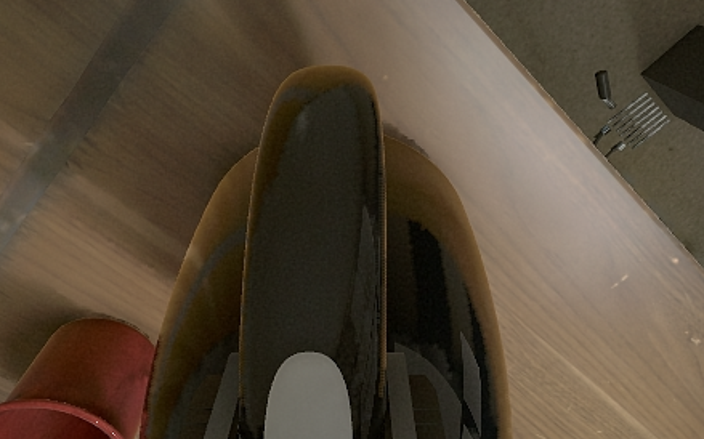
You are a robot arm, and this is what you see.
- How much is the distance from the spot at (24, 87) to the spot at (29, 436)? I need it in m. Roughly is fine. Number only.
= 0.22
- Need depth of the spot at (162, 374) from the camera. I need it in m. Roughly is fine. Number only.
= 0.17
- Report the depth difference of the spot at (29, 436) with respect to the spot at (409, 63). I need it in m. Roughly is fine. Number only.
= 0.06
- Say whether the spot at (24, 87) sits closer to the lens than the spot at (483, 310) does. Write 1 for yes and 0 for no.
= 0
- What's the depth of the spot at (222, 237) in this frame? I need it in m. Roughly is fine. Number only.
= 0.21
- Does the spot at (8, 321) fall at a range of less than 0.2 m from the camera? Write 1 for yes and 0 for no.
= 0
